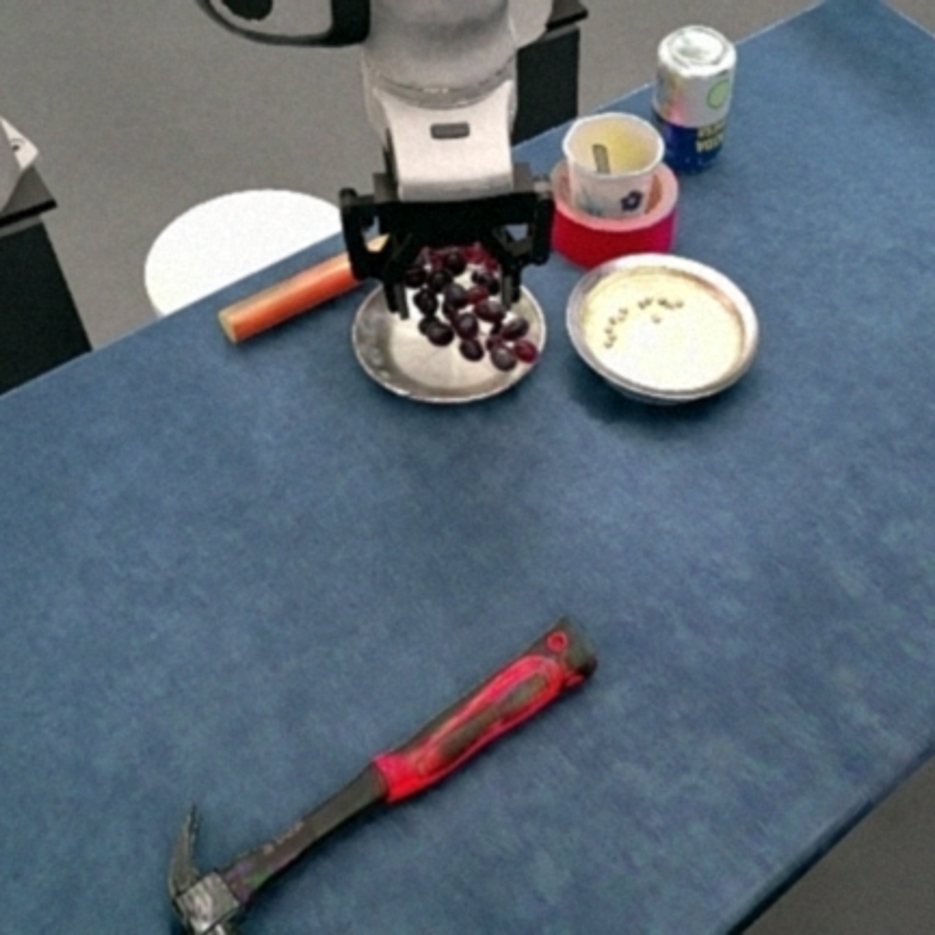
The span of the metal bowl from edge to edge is one hundred thirty-eight millimetres.
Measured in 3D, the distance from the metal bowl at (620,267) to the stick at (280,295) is two hundred forty-seven millimetres.
